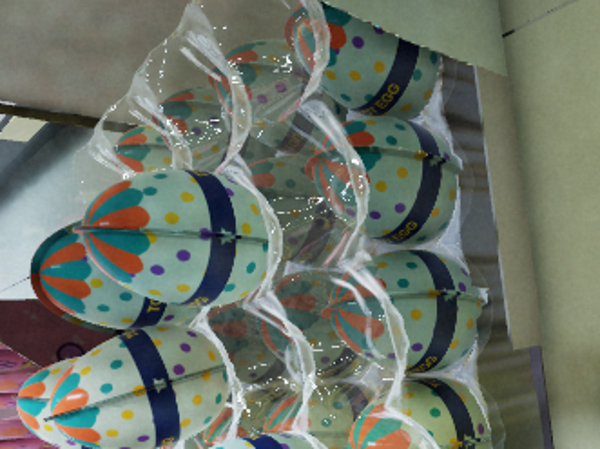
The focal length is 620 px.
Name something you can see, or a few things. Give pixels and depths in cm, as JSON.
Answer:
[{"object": "toy egg", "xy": [144, 243], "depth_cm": 21.5}]

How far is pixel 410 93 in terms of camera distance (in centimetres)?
24.9

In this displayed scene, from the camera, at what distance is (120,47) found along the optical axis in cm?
33.0

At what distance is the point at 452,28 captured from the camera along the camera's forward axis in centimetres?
24.3

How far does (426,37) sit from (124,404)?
174 millimetres

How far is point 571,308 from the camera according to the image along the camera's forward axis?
0.229 meters

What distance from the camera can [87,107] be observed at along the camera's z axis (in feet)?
1.299

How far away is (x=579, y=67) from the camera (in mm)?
234

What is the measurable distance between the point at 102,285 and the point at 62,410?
0.048m

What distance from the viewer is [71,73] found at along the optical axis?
354 millimetres

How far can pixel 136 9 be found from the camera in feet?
0.978

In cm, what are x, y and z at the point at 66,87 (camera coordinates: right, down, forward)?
(-11.1, -6.5, 37.0)

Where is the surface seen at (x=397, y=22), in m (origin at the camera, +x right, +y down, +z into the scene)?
(0.036, -0.068, 0.224)
